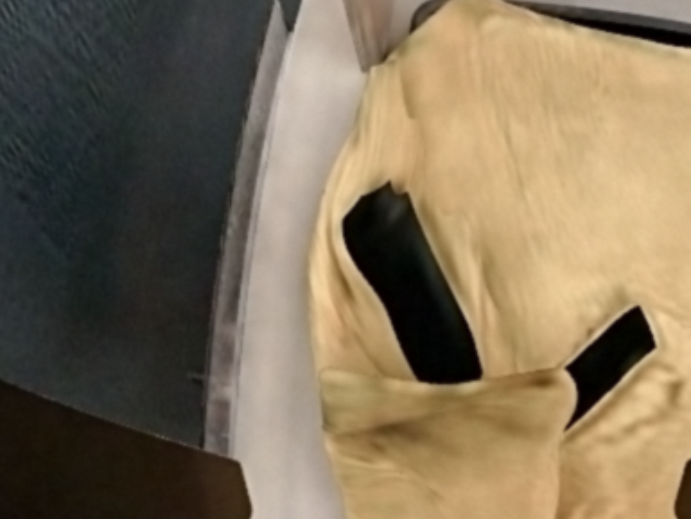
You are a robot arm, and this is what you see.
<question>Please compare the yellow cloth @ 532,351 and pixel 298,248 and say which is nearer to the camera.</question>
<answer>yellow cloth @ 532,351</answer>
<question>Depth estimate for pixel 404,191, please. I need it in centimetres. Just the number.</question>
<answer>14.9</answer>
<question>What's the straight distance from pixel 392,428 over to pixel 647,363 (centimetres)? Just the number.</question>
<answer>7.3</answer>
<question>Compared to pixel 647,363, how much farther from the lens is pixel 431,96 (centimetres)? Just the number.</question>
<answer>4.0</answer>
